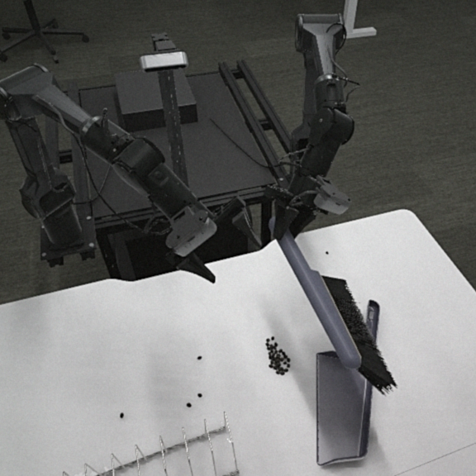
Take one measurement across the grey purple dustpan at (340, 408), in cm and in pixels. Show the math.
Actual span: about 10.3 cm
Endpoints: (316, 408), (371, 408)
Span in the image = 371 - 316 = 55 px
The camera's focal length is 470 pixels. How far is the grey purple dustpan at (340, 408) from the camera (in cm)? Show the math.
Depth = focal length * actual span / span in the image = 470 * 10.3 / 55 = 88.0 cm
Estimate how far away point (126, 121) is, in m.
1.440
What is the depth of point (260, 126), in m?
1.482
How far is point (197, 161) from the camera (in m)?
1.385
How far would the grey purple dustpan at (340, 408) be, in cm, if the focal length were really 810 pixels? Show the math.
Depth = focal length * actual span / span in the image = 810 * 10.3 / 55 = 151.7 cm
